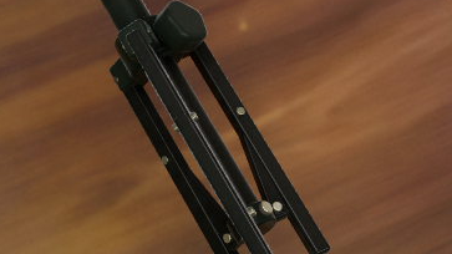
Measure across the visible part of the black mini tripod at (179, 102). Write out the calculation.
True span ~ 4.1 cm
Endpoints: (140, 125), (226, 77)
Span in the image = sqrt((226 - 140)**2 + (125 - 77)**2) = 98 px
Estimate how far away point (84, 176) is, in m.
0.669
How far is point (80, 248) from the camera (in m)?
0.647
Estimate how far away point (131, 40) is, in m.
0.584
